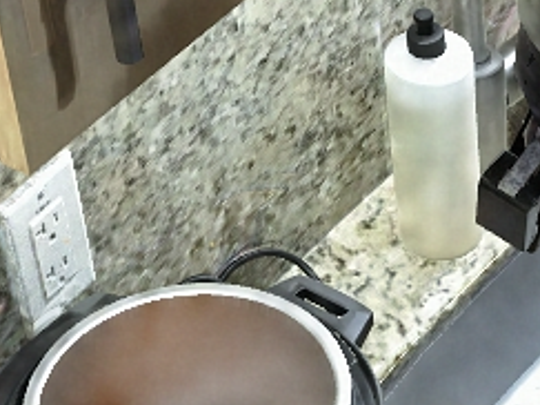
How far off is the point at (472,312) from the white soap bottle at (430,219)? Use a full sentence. The segment joining the white soap bottle at (430,219) and the point at (472,312) has a length of 9 cm.
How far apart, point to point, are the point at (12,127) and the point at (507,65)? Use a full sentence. The distance from the point at (12,127) to the point at (507,65) is 88 cm.
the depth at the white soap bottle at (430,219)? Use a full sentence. From where the picture was taken, the white soap bottle at (430,219) is about 183 cm away.
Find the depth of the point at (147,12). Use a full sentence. The z-distance from the camera to the point at (147,12) is 110 cm.
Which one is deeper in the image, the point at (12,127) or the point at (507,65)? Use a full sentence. Of the point at (507,65) and the point at (12,127), the camera is farther from the point at (507,65).
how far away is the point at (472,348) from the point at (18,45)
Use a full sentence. The estimated distance from the point at (472,348) to the point at (18,45) is 90 cm.
